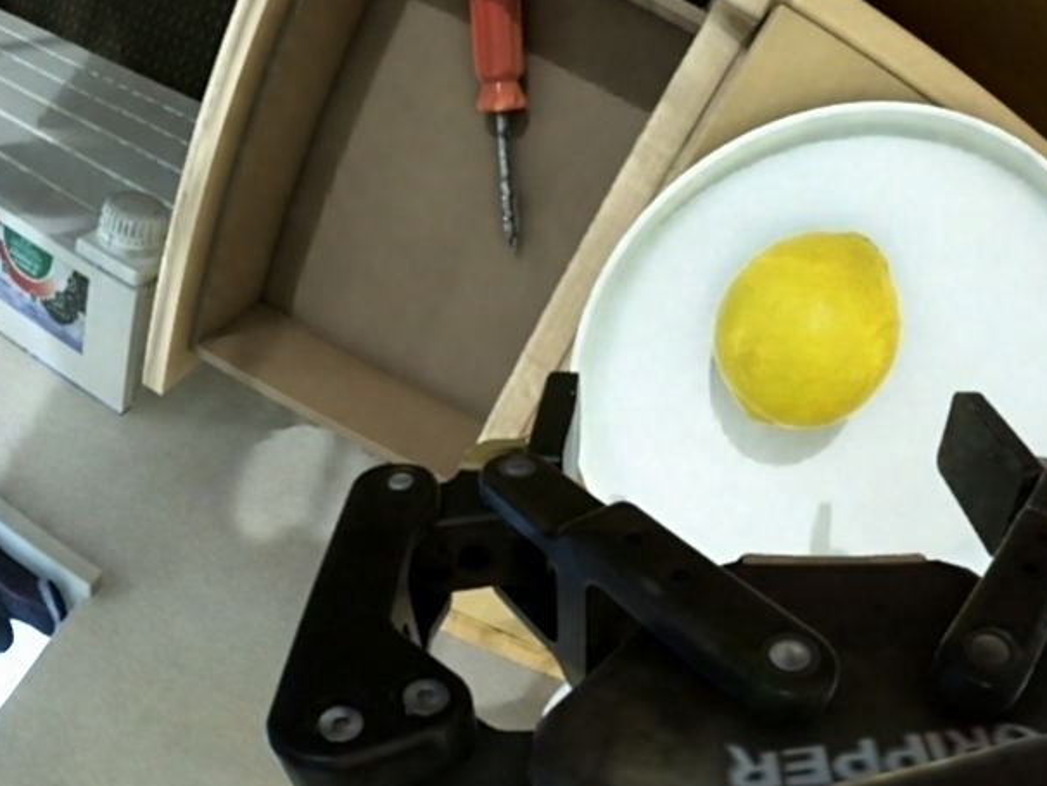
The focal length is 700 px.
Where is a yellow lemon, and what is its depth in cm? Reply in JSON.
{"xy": [831, 332], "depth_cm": 22.3}
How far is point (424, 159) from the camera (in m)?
0.446
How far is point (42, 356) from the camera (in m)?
0.468
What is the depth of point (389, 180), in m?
0.453
